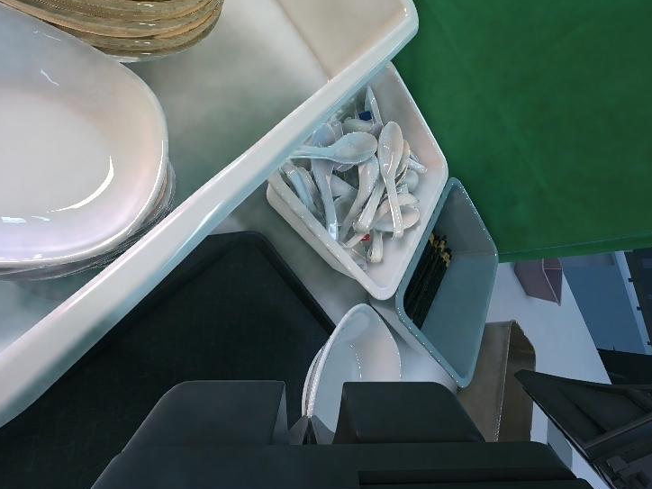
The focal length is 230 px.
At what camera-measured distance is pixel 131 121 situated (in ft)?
0.48

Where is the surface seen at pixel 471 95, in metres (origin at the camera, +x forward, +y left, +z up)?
(0.357, -0.225, 0.230)

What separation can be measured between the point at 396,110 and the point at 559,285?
0.91 m

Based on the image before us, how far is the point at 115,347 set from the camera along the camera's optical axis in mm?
212

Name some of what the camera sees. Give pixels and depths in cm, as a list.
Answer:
- white spoon (393, 152): 33.8 cm
- grey blue bin (464, 316): 44.9 cm

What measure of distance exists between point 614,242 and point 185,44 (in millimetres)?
667

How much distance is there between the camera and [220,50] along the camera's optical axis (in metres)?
0.29

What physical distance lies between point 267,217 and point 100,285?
216 mm

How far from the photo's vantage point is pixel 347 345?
8.21 inches

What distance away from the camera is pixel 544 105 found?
0.32 m

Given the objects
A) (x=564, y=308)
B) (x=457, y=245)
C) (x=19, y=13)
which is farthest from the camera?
(x=564, y=308)

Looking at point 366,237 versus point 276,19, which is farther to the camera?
point 276,19

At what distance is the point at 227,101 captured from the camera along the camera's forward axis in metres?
0.29

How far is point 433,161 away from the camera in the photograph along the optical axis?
0.42 meters

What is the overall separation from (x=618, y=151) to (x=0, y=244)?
596 millimetres

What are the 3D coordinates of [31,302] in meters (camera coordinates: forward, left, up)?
(0.172, 0.214, -0.041)

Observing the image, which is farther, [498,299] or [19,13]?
[498,299]

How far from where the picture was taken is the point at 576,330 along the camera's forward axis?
3.993 feet
